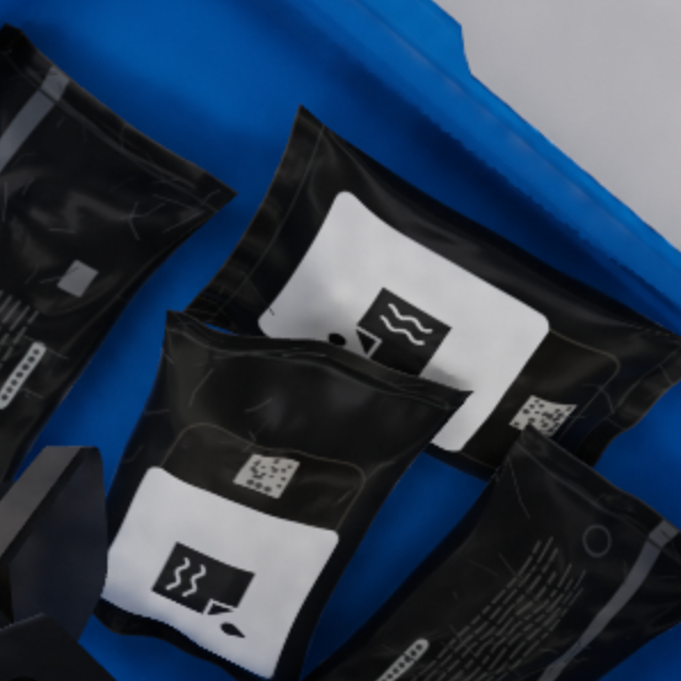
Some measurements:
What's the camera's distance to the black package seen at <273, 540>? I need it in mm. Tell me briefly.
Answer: The black package seen at <273, 540> has a depth from the camera of 305 millimetres.
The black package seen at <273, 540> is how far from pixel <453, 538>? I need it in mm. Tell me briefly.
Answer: The black package seen at <273, 540> lies at a distance from pixel <453, 538> of about 55 millimetres.
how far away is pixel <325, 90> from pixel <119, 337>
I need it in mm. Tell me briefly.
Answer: As the crow flies, pixel <119, 337> to pixel <325, 90> is 100 millimetres.
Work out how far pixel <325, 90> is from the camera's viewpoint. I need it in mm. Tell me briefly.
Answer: From the lens, pixel <325, 90> is about 307 millimetres away.
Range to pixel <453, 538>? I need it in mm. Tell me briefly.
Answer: Measured from the camera, pixel <453, 538> is 319 millimetres away.
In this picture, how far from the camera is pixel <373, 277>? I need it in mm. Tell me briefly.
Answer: The range from the camera to pixel <373, 277> is 288 millimetres.
